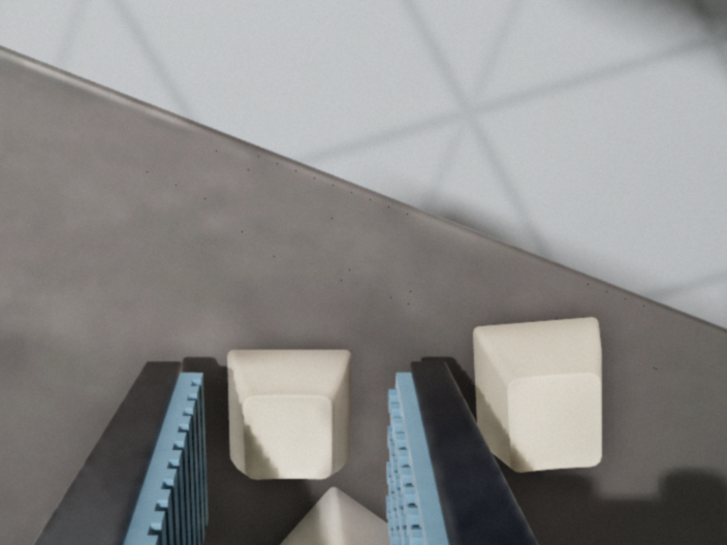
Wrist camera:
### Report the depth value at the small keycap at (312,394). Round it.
around 14 centimeters

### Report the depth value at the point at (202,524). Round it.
around 13 centimeters

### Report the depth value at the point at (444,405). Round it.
around 12 centimeters

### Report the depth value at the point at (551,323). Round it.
around 15 centimeters

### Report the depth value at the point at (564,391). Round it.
around 14 centimeters

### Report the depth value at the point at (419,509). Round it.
around 10 centimeters

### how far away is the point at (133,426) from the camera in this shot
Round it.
around 12 centimeters

